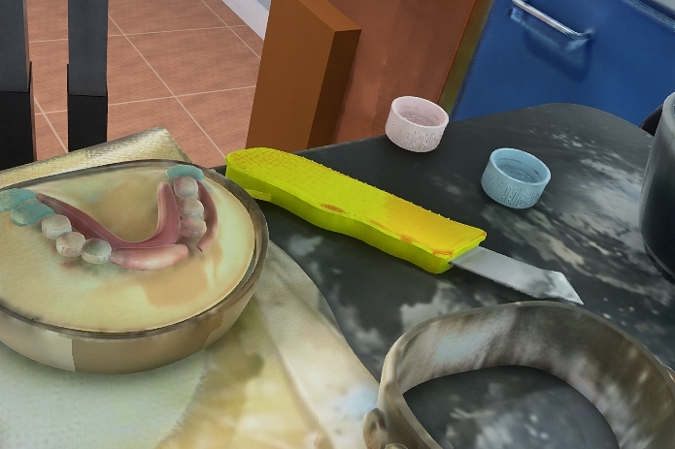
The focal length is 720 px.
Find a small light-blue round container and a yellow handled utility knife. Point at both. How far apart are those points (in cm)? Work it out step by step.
Small light-blue round container: pixel (513, 167), depth: about 37.9 cm
Yellow handled utility knife: pixel (387, 228), depth: about 30.9 cm
Offset across the image: about 8.3 cm
Depth offset = 37.9 - 30.9 = 7.0 cm
Distance = sqrt(offset across the image^2 + depth offset^2) = sqrt(8.3^2 + 7.0^2) = 10.9 cm
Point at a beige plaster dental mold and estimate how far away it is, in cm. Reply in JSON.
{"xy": [64, 304], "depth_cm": 22.4}
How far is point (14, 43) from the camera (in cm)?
84.9
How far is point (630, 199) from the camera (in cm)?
39.3
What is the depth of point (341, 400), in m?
0.25
